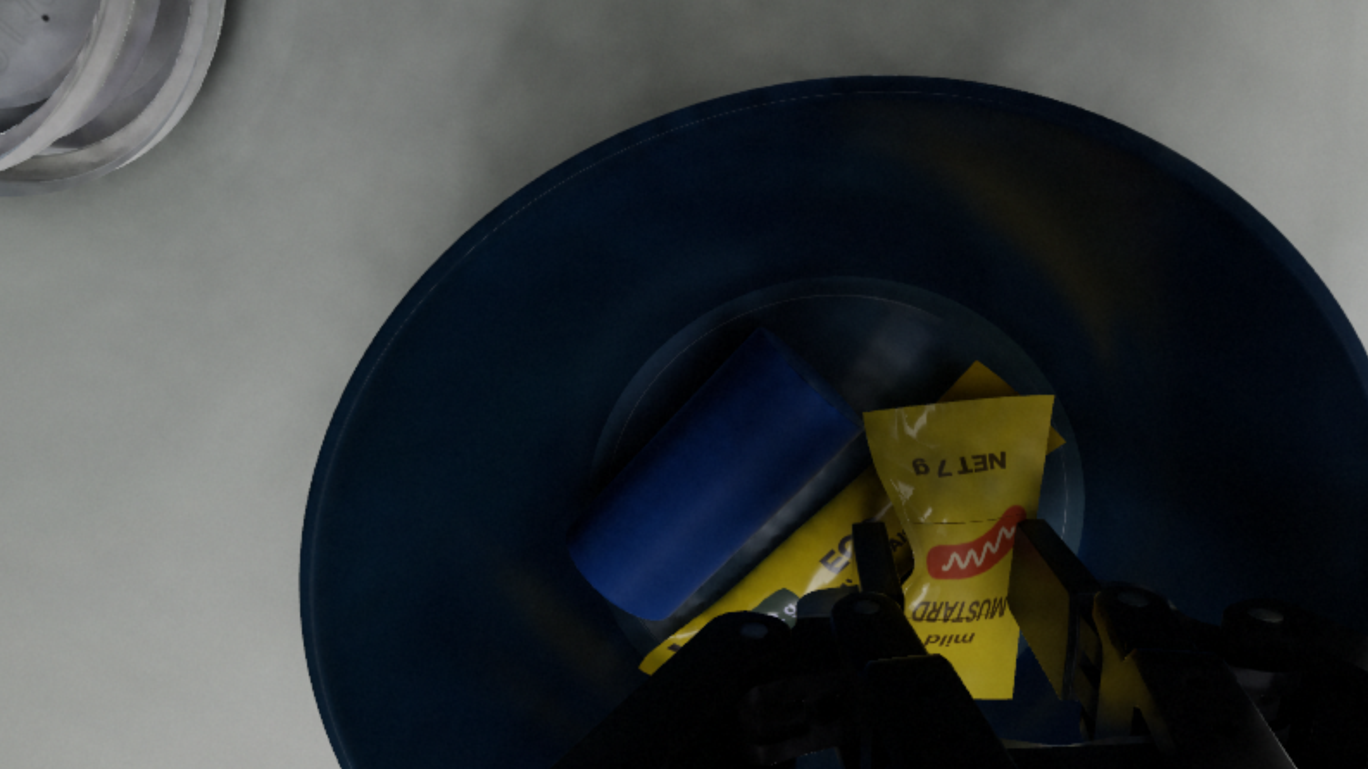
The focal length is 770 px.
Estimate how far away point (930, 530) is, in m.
0.160
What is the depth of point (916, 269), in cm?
15.5
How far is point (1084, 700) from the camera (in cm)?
13.3
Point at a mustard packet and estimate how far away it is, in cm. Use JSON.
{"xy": [951, 606], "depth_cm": 17.0}
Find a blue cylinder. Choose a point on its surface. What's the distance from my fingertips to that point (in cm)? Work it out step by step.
Where the fingertips would meet: pixel (946, 563), depth ≈ 17.2 cm
Blue cylinder: pixel (706, 518), depth ≈ 15.1 cm
Forward = object depth - fingertip depth = 15.1 - 17.2 = -2.1 cm
Right of the fingertips ≈ -5.1 cm
Down from the fingertips ≈ -1.1 cm
Total distance = sqrt(forward^2 + right^2 + down^2) = sqrt((-2.1)^2 + (-5.1)^2 + (-1.1)^2) = 5.6 cm
